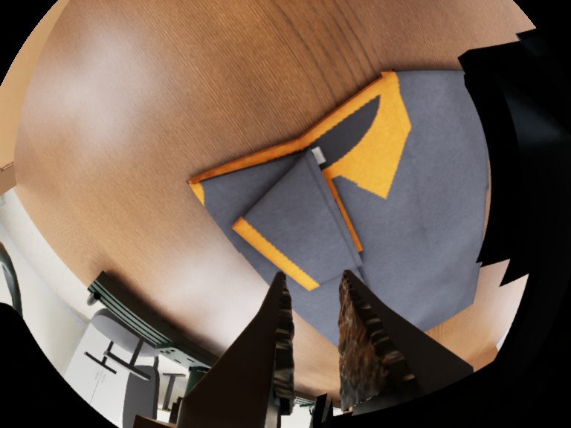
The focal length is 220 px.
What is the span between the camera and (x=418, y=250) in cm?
19.3

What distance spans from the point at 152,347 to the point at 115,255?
45.34 inches

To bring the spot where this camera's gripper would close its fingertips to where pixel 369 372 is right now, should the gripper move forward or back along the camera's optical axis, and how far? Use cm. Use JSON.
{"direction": "back", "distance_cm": 5.5}

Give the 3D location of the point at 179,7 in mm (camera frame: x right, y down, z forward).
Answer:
(-77, -150, 90)

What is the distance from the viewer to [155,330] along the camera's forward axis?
0.785 ft

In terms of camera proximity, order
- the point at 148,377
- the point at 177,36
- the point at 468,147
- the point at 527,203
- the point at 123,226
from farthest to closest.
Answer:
the point at 148,377 → the point at 123,226 → the point at 468,147 → the point at 177,36 → the point at 527,203

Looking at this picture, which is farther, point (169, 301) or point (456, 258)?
point (169, 301)

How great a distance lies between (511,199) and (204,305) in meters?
0.287

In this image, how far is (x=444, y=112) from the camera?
0.121 m

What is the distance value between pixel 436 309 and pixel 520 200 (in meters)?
0.362

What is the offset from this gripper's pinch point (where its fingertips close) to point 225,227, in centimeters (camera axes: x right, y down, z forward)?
(-6.3, -2.2, 6.7)

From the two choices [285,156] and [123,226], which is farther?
[123,226]

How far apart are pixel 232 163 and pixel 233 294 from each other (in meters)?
0.152

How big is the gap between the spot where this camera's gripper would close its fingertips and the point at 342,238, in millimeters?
77

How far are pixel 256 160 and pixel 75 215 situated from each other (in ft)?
0.801

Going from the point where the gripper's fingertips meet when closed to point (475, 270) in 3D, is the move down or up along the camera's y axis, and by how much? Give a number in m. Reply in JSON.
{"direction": "down", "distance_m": 0.048}

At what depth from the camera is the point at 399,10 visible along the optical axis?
9.1cm

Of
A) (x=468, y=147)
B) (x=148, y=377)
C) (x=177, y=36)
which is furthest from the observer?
(x=148, y=377)

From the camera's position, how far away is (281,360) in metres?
0.046

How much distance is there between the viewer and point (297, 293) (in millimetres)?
213

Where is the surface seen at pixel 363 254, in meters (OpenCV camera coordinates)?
(0.075, 0.038, 0.193)

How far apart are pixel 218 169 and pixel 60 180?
21.8 cm

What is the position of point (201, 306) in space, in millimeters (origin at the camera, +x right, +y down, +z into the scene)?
(-108, 118, 244)

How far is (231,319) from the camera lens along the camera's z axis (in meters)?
0.256

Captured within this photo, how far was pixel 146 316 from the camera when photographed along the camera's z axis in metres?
0.237

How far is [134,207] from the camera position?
0.173 metres

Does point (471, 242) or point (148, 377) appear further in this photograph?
point (148, 377)
